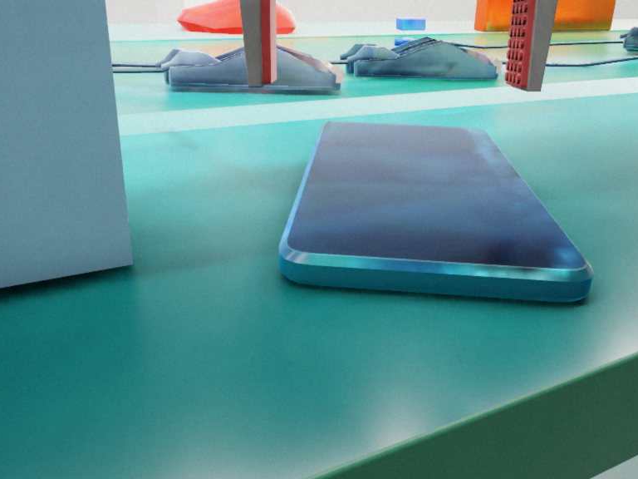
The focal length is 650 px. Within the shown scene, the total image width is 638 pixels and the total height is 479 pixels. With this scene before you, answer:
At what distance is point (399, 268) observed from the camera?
0.16 metres

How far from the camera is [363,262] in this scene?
0.534ft

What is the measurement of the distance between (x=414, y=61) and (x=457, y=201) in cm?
37.4

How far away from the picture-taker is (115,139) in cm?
16.5

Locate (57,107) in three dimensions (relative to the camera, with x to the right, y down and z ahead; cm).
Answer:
(-6.2, -3.1, 15.6)

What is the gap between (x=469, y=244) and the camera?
0.17 m

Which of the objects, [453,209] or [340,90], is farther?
[340,90]

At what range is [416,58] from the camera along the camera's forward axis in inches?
21.68

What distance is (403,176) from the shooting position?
23.2 cm

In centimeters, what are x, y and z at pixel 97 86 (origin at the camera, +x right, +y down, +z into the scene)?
(-5.4, -3.7, 15.8)

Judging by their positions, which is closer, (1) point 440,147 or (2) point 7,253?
(2) point 7,253

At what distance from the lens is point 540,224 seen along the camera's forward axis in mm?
188

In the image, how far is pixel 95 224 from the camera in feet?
0.56

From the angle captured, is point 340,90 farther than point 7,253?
Yes

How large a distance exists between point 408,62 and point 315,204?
1.264ft

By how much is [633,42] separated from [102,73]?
0.81 meters

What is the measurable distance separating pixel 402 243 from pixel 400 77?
0.41 m
